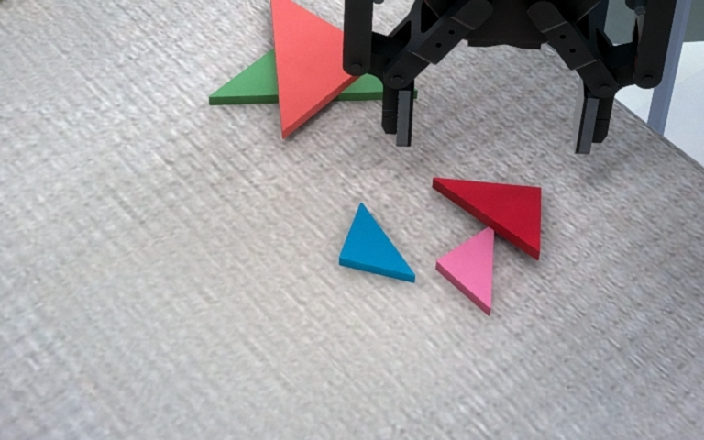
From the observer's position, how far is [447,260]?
83.6 cm

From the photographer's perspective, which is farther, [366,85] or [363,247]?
[366,85]

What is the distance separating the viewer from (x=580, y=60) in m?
0.789

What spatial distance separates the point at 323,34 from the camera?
0.925m

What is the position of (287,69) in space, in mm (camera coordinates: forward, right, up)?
(908, -31, 73)

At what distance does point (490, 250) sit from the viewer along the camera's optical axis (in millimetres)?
840

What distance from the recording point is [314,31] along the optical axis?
3.039 feet

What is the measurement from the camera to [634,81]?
0.803 metres

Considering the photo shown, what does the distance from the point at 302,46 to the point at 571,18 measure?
0.598 ft

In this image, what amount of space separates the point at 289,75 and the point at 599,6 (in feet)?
1.573

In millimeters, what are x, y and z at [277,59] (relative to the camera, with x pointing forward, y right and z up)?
(912, -36, 79)

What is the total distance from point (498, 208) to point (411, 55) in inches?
3.71

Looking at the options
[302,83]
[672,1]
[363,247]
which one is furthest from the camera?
[302,83]

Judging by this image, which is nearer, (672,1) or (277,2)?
(672,1)

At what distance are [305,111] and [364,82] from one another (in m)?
0.039

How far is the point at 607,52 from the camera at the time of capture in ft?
2.666

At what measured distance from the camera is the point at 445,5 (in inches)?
30.62
